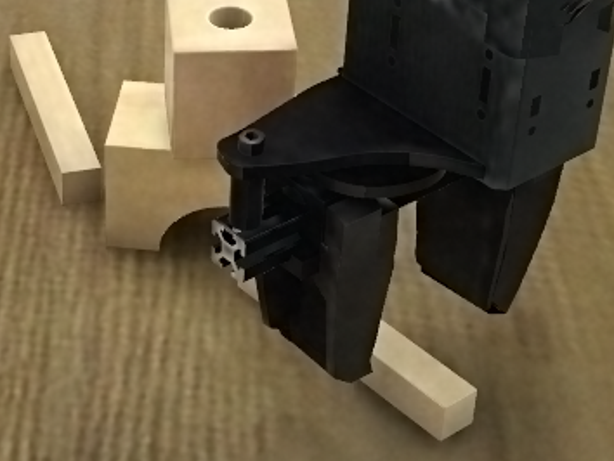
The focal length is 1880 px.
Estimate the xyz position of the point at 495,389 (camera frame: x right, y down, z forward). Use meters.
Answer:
(0.042, 0.036, 0.430)

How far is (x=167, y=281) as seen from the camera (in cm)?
45.5

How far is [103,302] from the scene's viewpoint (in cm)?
44.7

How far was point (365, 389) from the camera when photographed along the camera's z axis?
1.402 feet

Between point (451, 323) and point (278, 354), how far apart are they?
4.3 cm

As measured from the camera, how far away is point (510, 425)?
0.420 m

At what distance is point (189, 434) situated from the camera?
412 millimetres

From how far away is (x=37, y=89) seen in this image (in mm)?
501

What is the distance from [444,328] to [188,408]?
2.64 inches

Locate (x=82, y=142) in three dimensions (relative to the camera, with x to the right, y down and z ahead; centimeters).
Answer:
(-5.8, -2.3, 48.2)

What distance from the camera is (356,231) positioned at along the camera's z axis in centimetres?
36.7

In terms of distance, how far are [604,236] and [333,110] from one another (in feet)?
0.440

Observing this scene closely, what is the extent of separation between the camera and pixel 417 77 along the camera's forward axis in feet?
1.181

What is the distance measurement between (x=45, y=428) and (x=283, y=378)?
5.6cm

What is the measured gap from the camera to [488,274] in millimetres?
413

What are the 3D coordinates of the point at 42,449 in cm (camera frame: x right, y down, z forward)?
(-5.7, 4.8, 40.5)

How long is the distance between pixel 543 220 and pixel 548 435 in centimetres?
4.8

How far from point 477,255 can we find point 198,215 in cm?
9.1
